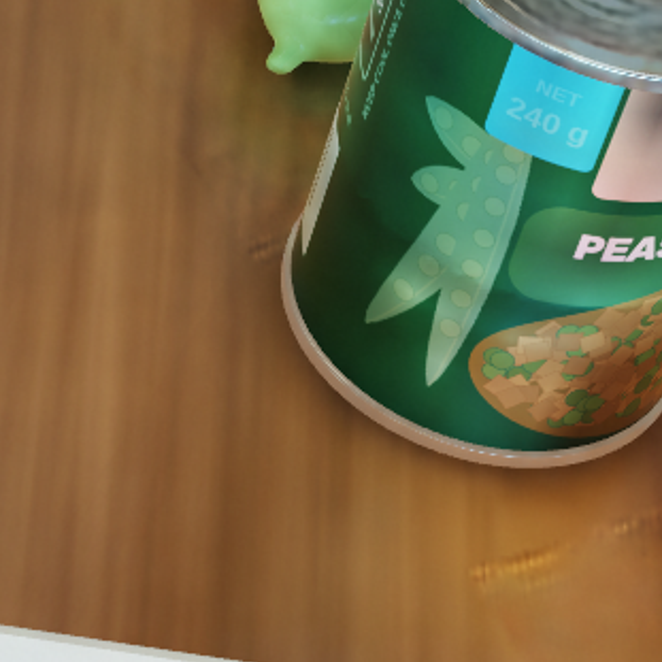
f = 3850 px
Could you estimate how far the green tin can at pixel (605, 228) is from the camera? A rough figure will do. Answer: About 57 centimetres
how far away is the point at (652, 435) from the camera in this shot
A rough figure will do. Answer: About 62 centimetres
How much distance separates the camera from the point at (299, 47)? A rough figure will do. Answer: About 64 centimetres
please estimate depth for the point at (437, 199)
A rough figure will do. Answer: About 57 centimetres
